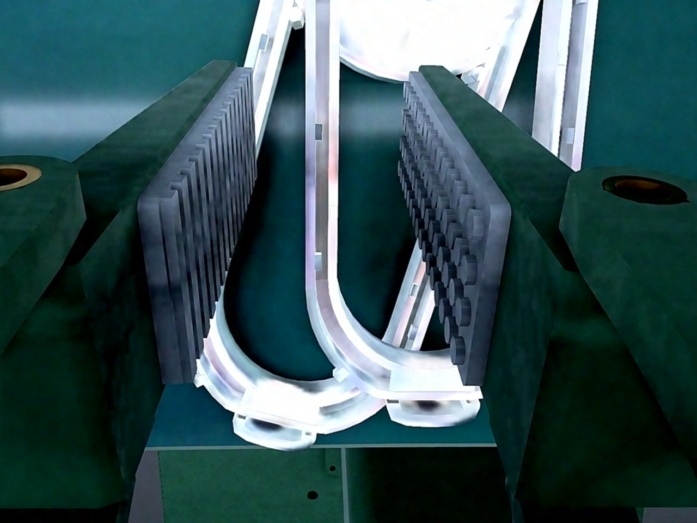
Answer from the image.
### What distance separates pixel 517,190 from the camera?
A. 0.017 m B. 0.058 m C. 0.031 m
B

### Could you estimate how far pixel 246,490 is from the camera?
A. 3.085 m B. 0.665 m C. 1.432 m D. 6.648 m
B

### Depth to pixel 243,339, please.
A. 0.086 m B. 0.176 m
B

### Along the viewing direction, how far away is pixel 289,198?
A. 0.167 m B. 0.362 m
A

